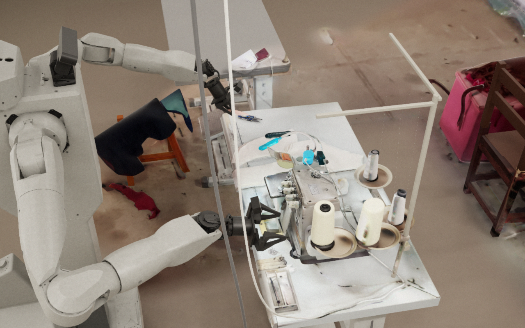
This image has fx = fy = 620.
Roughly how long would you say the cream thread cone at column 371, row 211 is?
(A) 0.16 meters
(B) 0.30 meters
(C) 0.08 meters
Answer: A
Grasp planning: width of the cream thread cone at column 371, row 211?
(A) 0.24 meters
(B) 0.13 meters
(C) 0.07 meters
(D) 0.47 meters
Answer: C
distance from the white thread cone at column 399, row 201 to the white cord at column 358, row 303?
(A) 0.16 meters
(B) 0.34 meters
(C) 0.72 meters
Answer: B
